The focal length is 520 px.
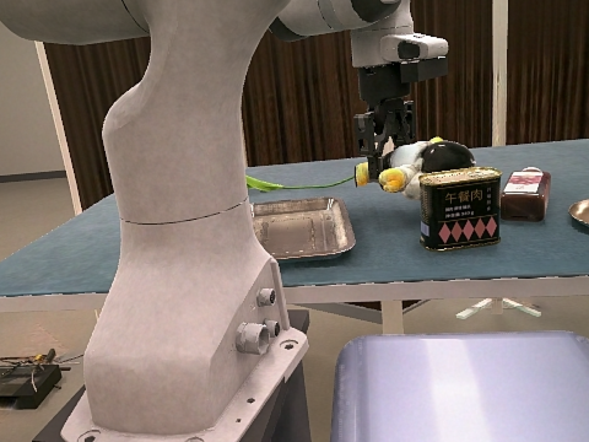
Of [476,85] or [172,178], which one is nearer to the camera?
[172,178]

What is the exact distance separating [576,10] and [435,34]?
36.7cm

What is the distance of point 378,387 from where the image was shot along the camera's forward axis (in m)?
0.366

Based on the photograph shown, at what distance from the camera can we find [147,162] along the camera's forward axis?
37.7cm

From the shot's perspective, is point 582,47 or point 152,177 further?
point 582,47

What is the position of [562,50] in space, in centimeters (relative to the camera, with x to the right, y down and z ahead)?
(73.8, -46.9, 145.6)

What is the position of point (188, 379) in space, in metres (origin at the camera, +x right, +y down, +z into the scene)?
(-0.072, 0.108, 0.350)

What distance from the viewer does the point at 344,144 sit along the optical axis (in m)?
1.483

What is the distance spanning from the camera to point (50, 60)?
4.617 ft

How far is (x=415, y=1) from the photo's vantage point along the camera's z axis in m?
1.367

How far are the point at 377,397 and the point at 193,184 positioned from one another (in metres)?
0.201

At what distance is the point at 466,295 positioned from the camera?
0.596m

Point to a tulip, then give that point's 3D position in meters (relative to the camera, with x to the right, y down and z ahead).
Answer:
(260, 184), at (-0.069, -0.073, 1.042)

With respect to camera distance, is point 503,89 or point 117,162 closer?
point 117,162

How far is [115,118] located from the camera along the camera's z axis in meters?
0.378

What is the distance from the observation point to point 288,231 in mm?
792

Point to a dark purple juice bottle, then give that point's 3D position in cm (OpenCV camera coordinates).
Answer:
(515, 197), at (30.3, -3.3, 72.2)

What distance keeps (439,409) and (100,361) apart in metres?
0.235

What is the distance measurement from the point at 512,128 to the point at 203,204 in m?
1.477
